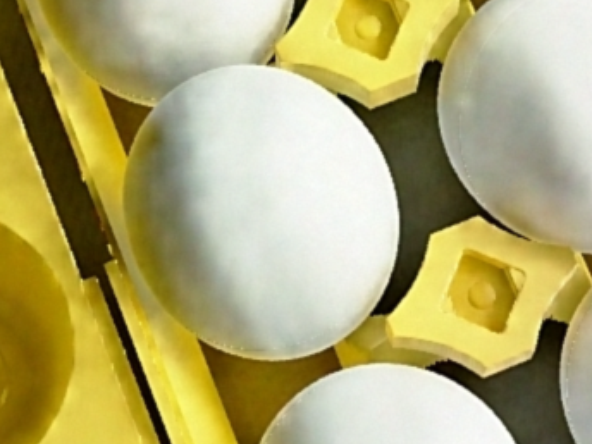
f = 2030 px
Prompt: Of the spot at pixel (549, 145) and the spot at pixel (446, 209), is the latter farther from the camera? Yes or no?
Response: Yes

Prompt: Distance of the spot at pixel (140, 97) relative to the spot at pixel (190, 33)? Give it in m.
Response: 0.019 m

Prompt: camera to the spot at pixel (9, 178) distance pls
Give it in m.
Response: 0.291 m

